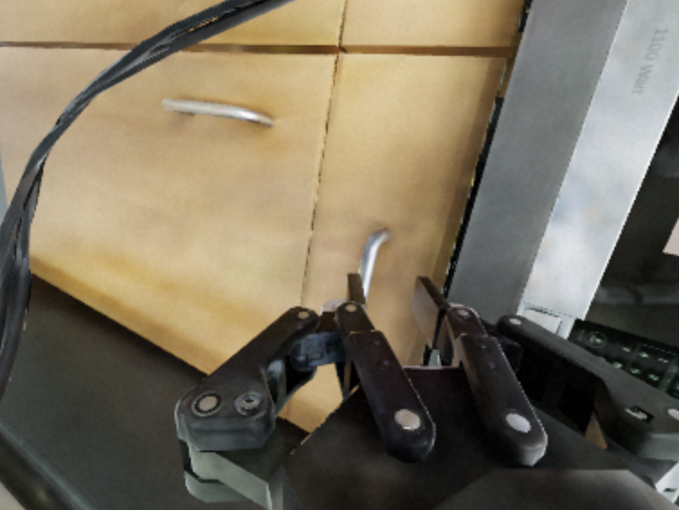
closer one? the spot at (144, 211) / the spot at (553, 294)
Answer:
the spot at (553, 294)
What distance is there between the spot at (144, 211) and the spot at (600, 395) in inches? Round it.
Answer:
17 inches
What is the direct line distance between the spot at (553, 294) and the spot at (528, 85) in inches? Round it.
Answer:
9 inches
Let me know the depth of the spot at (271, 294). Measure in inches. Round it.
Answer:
12 inches
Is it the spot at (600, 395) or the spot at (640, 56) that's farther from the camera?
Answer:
the spot at (640, 56)
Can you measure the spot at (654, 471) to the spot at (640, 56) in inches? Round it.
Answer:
13 inches
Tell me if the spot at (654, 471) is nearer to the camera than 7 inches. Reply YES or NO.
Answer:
YES
